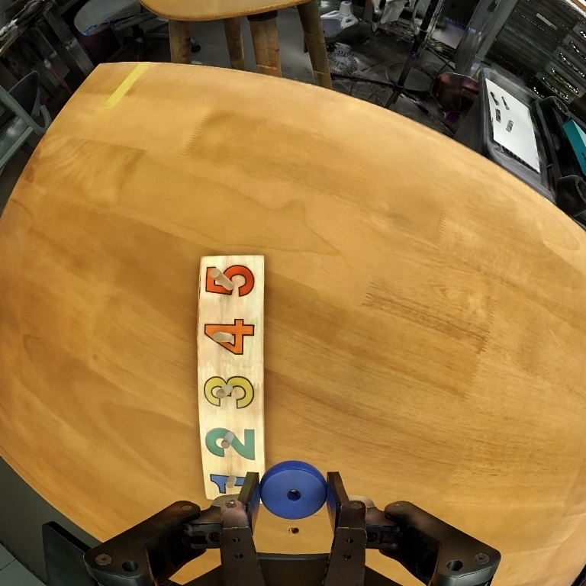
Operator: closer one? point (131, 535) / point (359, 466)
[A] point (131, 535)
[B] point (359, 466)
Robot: A
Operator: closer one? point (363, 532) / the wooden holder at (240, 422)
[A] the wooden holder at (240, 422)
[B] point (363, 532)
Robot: B
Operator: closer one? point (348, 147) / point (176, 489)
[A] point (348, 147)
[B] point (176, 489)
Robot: B
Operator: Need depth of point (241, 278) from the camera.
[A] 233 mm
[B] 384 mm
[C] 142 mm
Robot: A
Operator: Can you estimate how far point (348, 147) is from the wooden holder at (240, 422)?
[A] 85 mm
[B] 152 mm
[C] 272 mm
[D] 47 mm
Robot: C
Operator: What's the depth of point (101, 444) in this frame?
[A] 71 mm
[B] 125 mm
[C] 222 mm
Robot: C
